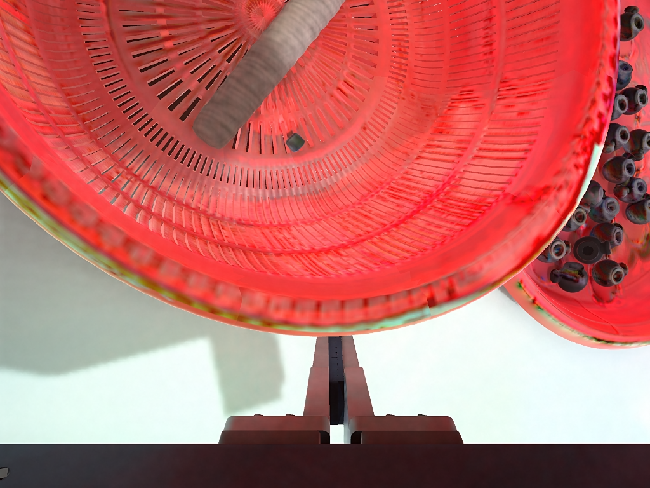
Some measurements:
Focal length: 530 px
Input: What is the depth value of the red basket at column 512, row 171? Measure in mm.
Output: 208 millimetres.
Input: camera to the spot at column 473, row 255 distance pls
Measure in mm.
Output: 181 millimetres.
Input: What is the distance between the camera and the spot at column 560, row 197? Measure in mm.
Output: 191 millimetres.
Input: What depth would a depth sensor at the camera report for the spot at column 623, row 182? Measure in mm.
Output: 321 millimetres.
